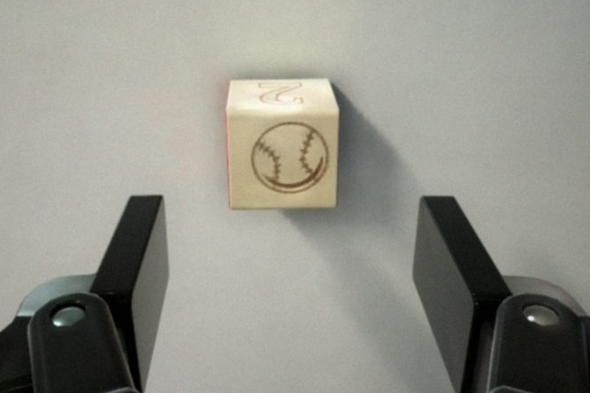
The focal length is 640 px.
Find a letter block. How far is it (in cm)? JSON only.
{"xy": [293, 132], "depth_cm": 16.9}
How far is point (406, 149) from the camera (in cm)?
20.5
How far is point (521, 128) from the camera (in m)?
0.202
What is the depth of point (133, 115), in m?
0.200
